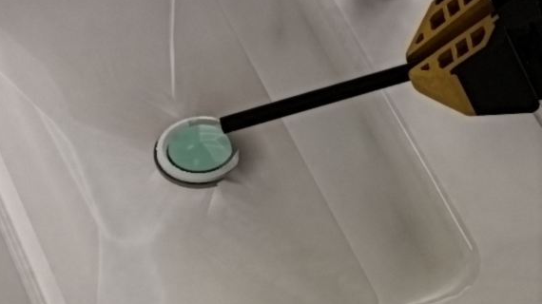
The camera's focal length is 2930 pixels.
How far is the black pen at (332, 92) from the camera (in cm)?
163.8
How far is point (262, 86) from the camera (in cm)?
201.1
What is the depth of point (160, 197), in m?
1.98
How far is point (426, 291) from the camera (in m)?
1.80
